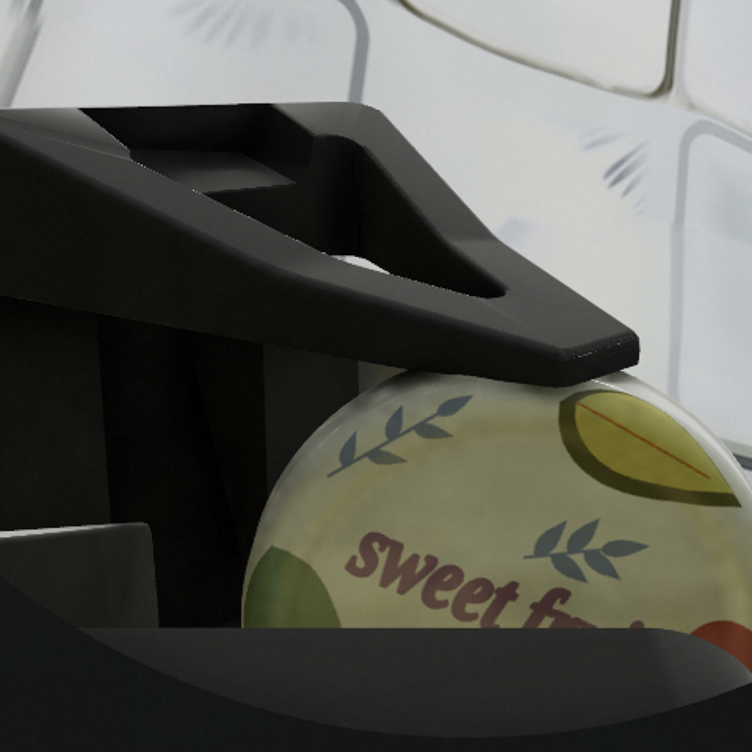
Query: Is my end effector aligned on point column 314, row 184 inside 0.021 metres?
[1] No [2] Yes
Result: 1
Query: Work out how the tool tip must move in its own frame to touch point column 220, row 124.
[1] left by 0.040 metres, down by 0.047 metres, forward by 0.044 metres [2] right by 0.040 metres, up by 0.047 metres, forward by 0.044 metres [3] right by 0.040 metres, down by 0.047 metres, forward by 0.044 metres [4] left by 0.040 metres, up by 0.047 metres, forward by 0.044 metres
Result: 4
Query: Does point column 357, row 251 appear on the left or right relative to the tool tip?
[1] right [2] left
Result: 2
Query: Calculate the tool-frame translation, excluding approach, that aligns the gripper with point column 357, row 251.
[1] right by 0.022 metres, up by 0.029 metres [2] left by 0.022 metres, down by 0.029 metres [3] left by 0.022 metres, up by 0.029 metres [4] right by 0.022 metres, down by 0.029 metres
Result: 3
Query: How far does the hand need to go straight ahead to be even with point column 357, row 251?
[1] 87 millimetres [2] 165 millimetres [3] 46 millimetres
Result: 3
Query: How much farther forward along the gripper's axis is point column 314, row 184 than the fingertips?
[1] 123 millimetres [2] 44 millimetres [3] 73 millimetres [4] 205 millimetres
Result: 2
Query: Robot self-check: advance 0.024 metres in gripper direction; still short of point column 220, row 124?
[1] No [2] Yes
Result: 2
